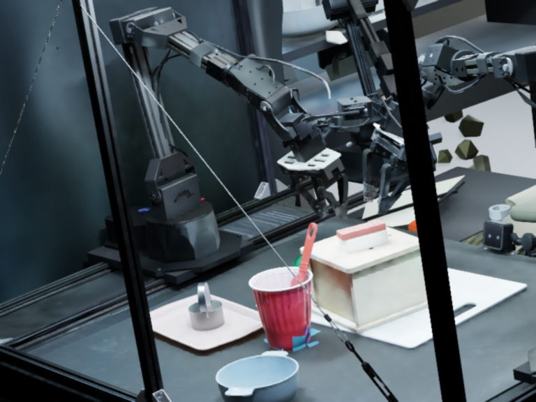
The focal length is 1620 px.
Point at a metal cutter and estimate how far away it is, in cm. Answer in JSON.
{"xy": [212, 312], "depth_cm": 262.8}
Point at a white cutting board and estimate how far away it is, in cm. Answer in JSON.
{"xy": [468, 294], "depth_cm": 261.0}
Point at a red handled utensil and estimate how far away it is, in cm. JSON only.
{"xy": [301, 278], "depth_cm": 252.4}
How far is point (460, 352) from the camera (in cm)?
240.9
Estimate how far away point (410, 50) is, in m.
1.742
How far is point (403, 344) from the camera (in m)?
2.459
